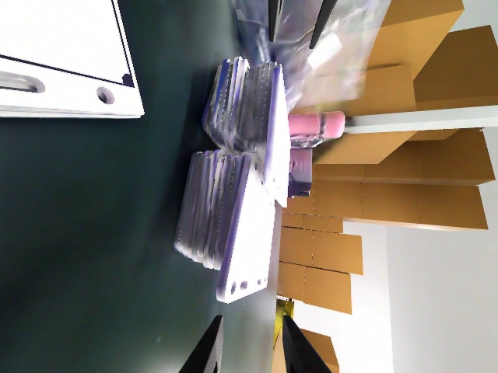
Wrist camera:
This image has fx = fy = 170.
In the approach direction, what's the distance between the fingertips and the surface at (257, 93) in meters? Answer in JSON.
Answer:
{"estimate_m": 0.113}
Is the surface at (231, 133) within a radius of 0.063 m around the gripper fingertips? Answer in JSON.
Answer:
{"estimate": false}
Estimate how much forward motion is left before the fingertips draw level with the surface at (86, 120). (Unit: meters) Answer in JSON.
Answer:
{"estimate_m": 0.027}
